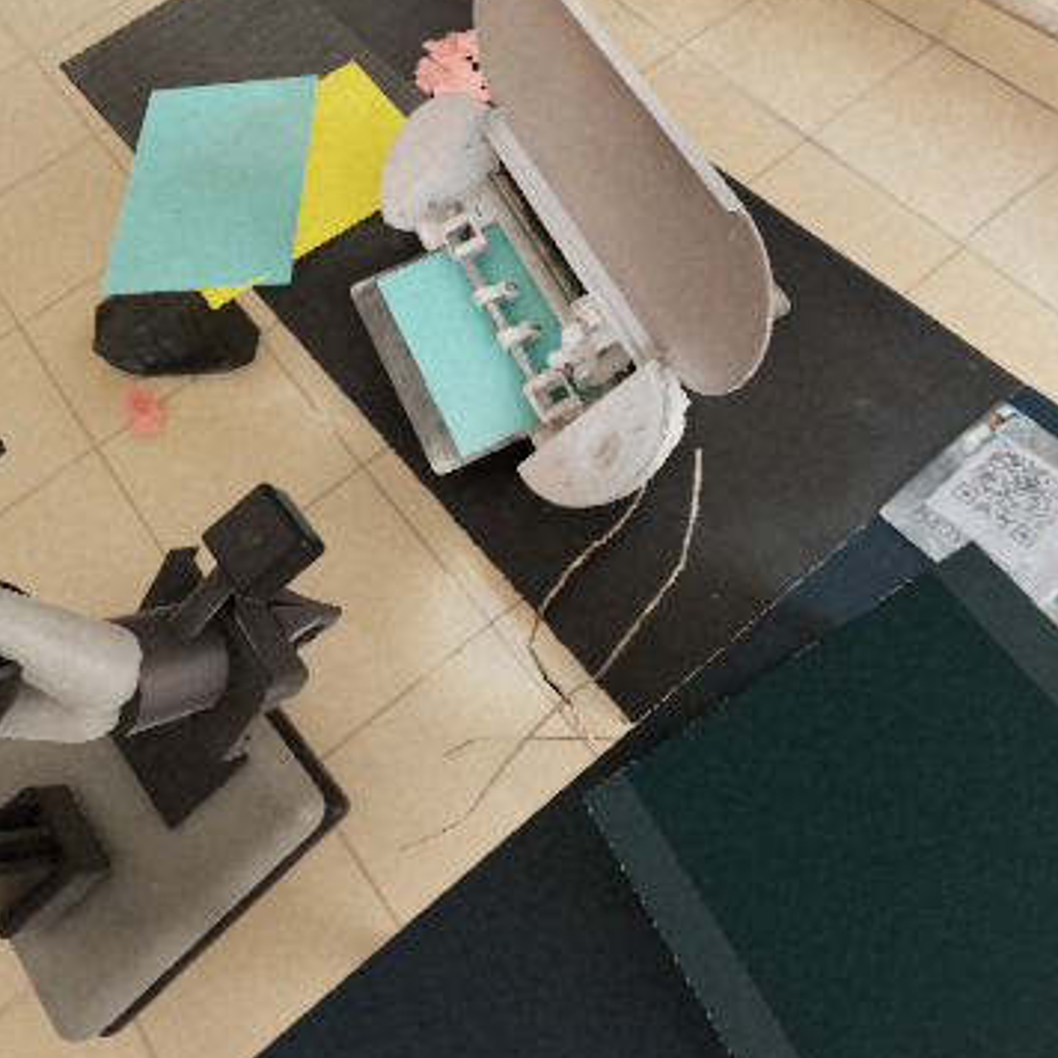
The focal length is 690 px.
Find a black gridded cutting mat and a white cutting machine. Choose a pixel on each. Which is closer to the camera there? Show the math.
Black gridded cutting mat: pixel (251, 7), depth ≈ 87.8 cm
White cutting machine: pixel (687, 277), depth ≈ 47.3 cm
Compare the depths: 47.3 < 87.8
Closer: white cutting machine
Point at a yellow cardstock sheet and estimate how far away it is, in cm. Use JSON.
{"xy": [355, 108], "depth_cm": 79.6}
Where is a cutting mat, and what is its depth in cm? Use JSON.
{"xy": [471, 405], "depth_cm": 61.1}
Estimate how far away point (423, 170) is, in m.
0.652
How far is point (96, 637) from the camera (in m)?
0.305
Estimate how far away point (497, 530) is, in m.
0.607
